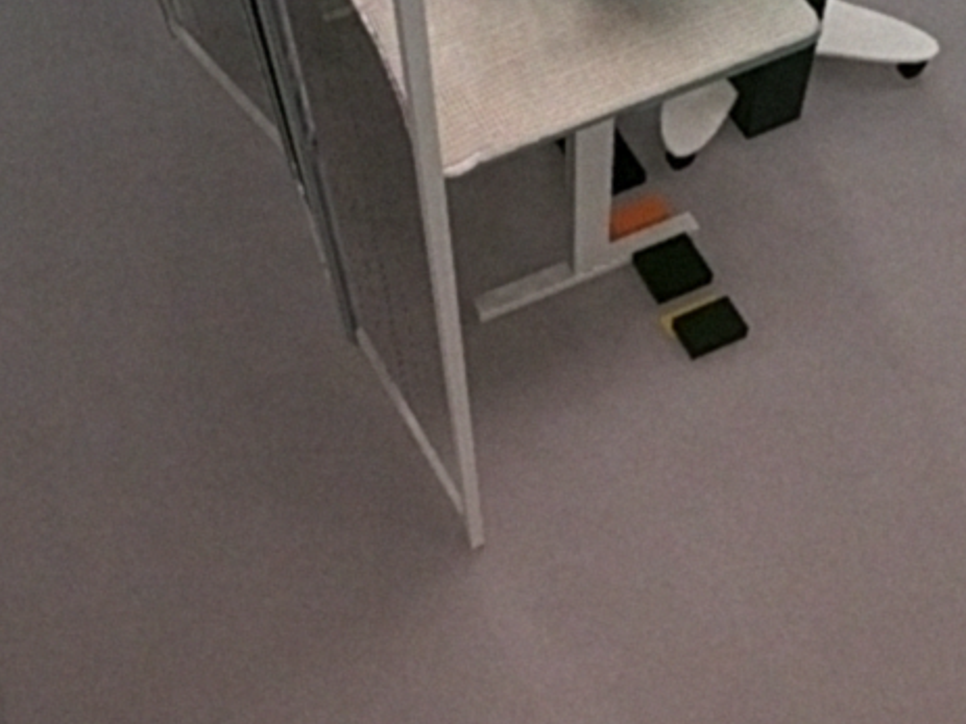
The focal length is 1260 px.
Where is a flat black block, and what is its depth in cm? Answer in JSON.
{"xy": [660, 261], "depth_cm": 265.3}
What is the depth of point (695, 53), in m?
2.062
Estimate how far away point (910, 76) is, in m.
2.942
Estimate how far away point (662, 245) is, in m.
2.676
